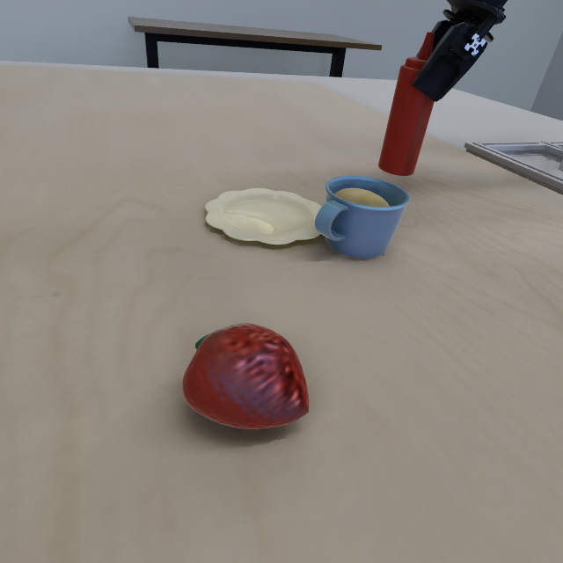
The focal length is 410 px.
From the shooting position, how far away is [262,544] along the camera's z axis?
12.9cm

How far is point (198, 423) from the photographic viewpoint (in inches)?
6.41

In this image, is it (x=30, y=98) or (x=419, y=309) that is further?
(x=30, y=98)

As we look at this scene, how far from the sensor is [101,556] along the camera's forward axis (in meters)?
0.12

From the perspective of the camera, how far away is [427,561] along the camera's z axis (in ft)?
0.42

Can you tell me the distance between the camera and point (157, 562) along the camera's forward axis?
0.12 meters

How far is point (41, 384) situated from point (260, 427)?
96 mm

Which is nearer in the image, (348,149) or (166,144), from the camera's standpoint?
(166,144)

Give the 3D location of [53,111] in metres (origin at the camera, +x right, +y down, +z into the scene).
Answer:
(-0.296, -0.221, 0.529)

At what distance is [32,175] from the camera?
351 millimetres

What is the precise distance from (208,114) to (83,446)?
0.53 m

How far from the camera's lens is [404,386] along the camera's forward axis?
18.9 cm

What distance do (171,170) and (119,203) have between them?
0.09m

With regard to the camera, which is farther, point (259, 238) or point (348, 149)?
point (348, 149)

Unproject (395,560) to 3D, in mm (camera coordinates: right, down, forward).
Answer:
(36, 88, 128)

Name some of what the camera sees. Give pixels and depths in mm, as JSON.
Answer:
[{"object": "red strawberry", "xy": [262, 368], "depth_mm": 144}, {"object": "blue cup", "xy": [380, 223], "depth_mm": 263}, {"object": "red squeeze bottle", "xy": [420, 108], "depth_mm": 337}, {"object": "cream plate", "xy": [298, 220], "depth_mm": 319}]

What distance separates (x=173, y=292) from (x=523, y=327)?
0.20m

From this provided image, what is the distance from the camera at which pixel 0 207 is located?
0.30 meters
